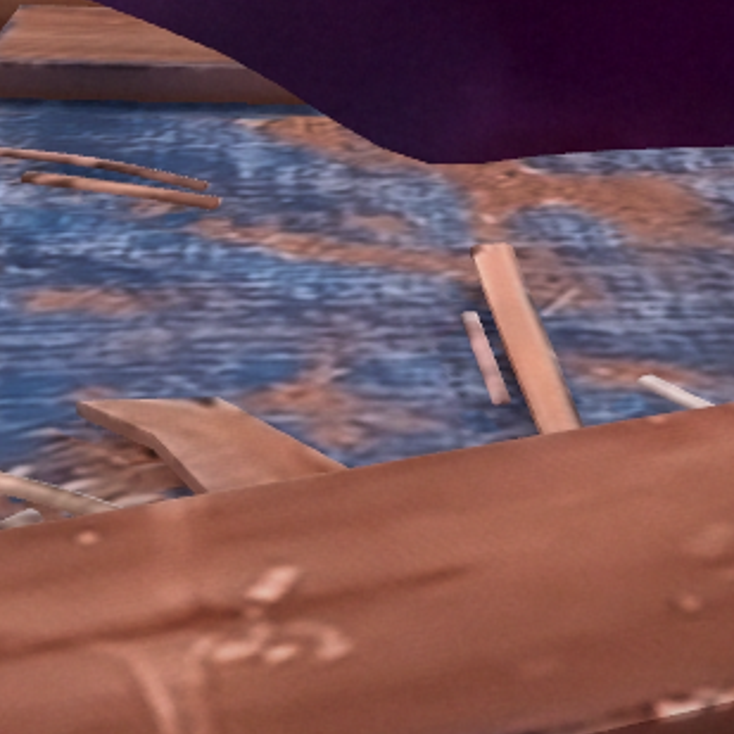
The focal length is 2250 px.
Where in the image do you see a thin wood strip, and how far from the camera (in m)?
(105, 162), 0.499 m

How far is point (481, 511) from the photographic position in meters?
0.336

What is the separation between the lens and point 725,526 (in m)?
0.332

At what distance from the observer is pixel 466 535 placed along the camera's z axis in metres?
0.330

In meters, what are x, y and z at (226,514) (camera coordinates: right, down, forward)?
(-0.021, 0.022, 0.335)

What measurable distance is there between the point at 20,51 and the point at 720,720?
0.314 m

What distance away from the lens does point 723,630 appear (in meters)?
0.307

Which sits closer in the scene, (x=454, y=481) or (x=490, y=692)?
(x=490, y=692)

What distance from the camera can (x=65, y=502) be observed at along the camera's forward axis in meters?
0.355

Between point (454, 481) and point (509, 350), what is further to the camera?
point (509, 350)

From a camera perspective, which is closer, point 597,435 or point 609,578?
point 609,578

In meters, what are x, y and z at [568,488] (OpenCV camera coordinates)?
(0.031, 0.018, 0.342)

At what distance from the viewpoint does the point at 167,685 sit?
0.295 m

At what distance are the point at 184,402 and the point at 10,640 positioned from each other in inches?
3.53

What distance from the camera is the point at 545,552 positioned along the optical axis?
325mm

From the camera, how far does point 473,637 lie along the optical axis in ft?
1.002

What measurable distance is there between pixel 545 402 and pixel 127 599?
0.325 ft
